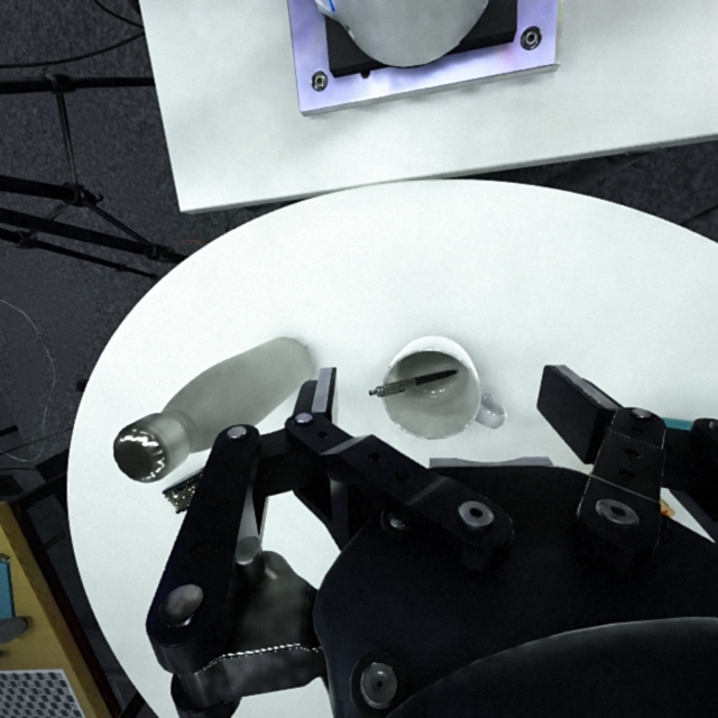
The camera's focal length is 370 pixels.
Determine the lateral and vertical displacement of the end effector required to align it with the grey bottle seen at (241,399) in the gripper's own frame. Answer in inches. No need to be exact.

The in-plane displacement from the gripper axis to the grey bottle seen at (241,399) amounts to 5 in left and 3 in down.

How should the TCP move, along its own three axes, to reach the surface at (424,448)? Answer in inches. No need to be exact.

Measured from the fingertips in the end effector's frame, the surface at (424,448) lies 2 in right, 8 in down and 9 in forward.

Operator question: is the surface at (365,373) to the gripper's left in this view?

yes

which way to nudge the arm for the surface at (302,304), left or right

For the surface at (302,304), it's left.

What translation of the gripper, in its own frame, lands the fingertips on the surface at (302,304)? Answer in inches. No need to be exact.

The fingertips will meet the surface at (302,304) after a gripper-frame move of 4 in left, 2 in down and 12 in forward.

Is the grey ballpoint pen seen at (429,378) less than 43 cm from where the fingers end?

yes

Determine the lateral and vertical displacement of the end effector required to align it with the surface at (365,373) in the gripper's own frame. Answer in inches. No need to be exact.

In the tool frame, pointing the fingers straight at the surface at (365,373) calls for a shift of 1 in left and 5 in down.

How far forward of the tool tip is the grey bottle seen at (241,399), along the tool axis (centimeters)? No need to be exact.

The grey bottle seen at (241,399) is 12 cm ahead.

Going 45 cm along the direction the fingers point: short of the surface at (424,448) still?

no

